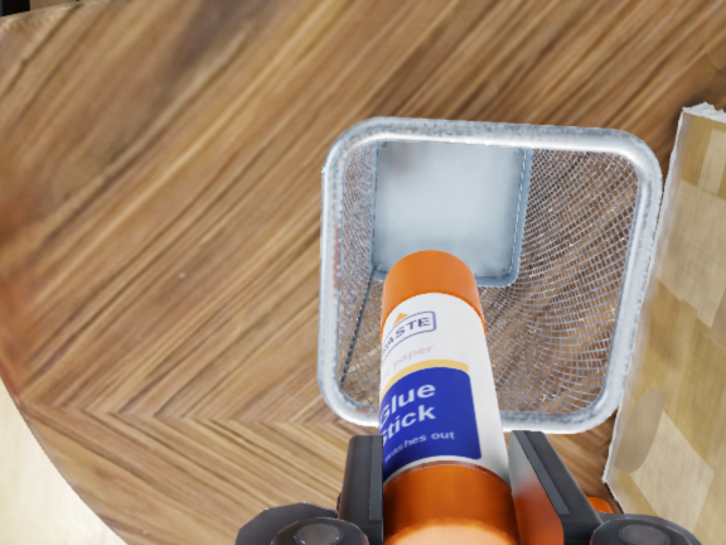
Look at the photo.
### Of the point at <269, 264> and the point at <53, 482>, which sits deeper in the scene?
the point at <53, 482>

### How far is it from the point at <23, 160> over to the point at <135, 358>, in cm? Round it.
11 centimetres

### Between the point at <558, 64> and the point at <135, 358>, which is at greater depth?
the point at <135, 358>

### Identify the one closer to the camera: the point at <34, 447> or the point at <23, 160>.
the point at <23, 160>

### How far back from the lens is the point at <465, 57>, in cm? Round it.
29 centimetres

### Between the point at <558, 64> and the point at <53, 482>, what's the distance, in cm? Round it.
164 centimetres

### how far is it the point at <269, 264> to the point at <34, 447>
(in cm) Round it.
149 centimetres

